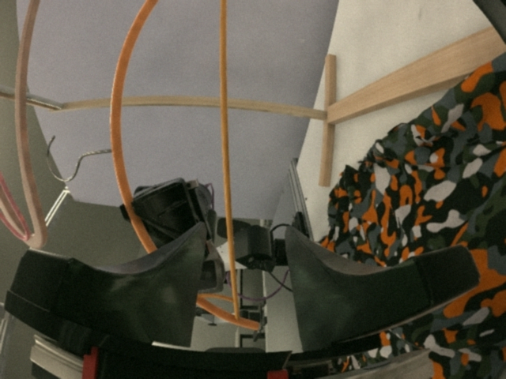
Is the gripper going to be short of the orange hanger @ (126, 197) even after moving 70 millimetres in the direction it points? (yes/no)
No.

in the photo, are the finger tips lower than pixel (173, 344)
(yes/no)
No.

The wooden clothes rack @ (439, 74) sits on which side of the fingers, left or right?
Right.

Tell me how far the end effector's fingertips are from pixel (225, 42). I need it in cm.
Around 13.2 centimetres.

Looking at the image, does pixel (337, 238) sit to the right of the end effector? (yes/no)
Yes.

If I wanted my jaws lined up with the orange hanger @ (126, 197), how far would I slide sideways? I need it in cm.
10.0 centimetres left.

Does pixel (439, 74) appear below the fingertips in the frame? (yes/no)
No.

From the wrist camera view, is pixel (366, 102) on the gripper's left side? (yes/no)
No.

